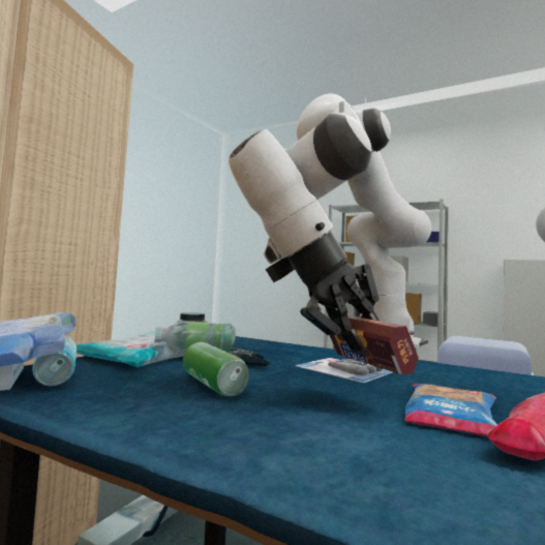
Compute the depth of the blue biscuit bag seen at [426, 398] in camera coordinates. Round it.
22 inches.
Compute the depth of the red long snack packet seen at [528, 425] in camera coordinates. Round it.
16 inches.
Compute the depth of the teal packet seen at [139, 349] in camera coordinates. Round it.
30 inches.
